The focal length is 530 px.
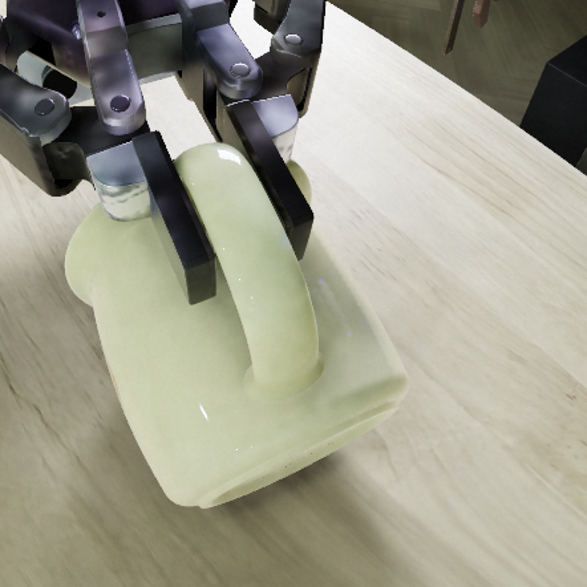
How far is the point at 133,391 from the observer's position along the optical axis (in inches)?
5.61

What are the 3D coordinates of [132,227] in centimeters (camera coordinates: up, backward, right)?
(1.8, -15.1, -4.8)

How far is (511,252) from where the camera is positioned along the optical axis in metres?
0.266

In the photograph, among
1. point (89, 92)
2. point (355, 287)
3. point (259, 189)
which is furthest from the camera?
point (89, 92)

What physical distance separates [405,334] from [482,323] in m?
0.039

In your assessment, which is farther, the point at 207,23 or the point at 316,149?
the point at 316,149

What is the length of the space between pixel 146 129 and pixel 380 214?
6.90 inches

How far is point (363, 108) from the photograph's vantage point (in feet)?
1.067

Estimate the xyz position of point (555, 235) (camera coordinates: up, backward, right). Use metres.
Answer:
(0.030, -0.274, 0.148)

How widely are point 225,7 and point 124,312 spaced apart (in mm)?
88

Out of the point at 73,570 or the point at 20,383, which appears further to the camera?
the point at 20,383

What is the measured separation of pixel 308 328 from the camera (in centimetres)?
11.4

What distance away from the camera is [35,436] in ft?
0.659

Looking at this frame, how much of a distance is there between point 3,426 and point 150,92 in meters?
0.223

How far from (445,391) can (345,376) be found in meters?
0.105

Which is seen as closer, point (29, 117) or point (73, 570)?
point (29, 117)

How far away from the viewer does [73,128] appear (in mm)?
119

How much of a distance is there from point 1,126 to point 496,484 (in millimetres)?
211

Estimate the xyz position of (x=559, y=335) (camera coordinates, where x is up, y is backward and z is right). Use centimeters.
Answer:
(-2.4, -23.8, 12.9)

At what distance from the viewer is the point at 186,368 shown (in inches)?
5.21

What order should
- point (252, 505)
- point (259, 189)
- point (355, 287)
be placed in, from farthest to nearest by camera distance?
point (252, 505)
point (355, 287)
point (259, 189)

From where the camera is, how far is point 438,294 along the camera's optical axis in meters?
0.250

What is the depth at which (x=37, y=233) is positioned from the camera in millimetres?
255
